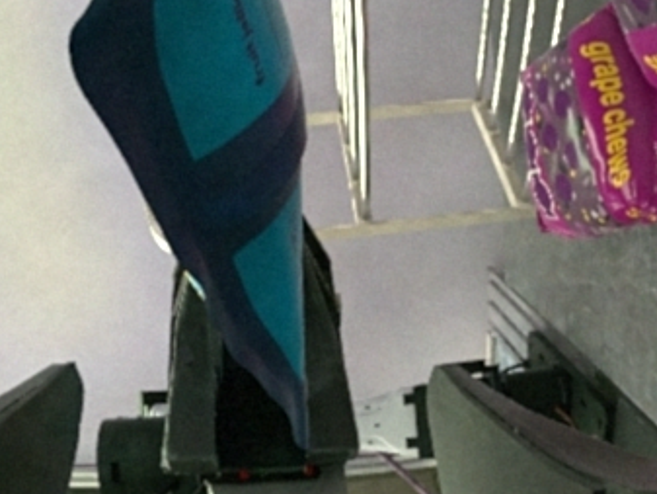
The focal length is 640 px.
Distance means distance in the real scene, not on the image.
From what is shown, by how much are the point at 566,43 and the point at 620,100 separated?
2.23 inches

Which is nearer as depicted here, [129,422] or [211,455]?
[211,455]

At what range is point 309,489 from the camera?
263 mm

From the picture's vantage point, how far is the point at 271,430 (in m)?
0.264

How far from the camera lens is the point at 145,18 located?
12.1cm

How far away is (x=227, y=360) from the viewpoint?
0.287m

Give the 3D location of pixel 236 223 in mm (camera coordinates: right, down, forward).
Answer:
(-24, -6, 170)

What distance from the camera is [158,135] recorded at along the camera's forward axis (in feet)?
0.465

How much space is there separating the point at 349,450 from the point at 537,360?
1.494 ft

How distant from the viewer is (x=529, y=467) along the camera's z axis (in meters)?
0.094

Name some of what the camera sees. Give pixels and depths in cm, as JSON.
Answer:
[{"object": "purple candy bag", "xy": [615, 153], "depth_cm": 36.4}, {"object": "blue candy bag", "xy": [162, 6], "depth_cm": 12.4}]

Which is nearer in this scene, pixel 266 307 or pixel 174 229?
pixel 174 229

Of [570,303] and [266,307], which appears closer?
[266,307]

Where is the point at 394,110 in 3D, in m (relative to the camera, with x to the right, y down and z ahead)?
(0.078, -0.156, 0.729)

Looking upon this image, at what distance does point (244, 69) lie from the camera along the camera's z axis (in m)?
0.158

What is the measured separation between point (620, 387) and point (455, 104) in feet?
1.253

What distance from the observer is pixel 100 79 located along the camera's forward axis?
11.9 cm

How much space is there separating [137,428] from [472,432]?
0.265 m
